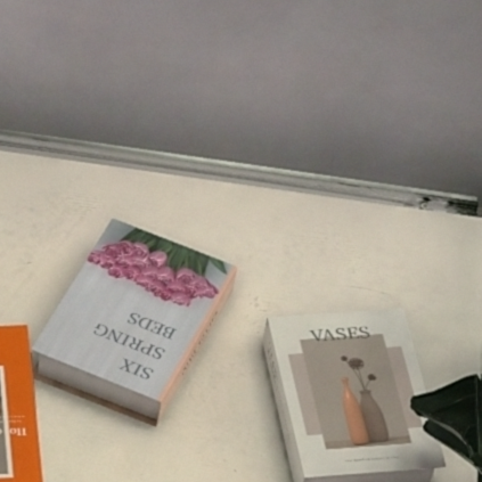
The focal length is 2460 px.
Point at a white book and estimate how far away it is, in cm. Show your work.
Location: (366, 427)
Edge pixels: (279, 417), (423, 385)
Size in pixels = sqrt((423 - 279)**2 + (417 - 385)**2) = 148 px
Physical size ~ 16.2 cm
Depth = focal length * physical size / size in pixels = 2460 * 16.2 / 148 = 269.3 cm
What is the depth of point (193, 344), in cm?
271.3
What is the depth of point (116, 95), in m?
2.966
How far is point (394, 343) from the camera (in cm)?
272.7
